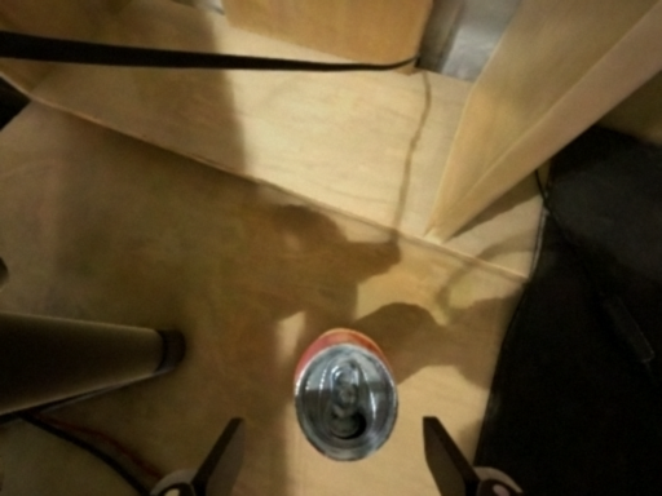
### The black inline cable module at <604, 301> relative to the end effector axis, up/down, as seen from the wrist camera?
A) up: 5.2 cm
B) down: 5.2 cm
A

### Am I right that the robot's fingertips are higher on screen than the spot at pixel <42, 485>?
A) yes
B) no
A

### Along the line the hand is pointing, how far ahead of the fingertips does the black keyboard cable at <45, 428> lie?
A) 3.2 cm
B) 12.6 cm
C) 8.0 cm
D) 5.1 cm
C

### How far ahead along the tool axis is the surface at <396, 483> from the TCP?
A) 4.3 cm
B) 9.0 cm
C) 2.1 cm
B

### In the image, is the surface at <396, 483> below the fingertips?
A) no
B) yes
B

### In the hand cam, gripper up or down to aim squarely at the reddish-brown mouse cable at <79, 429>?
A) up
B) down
B

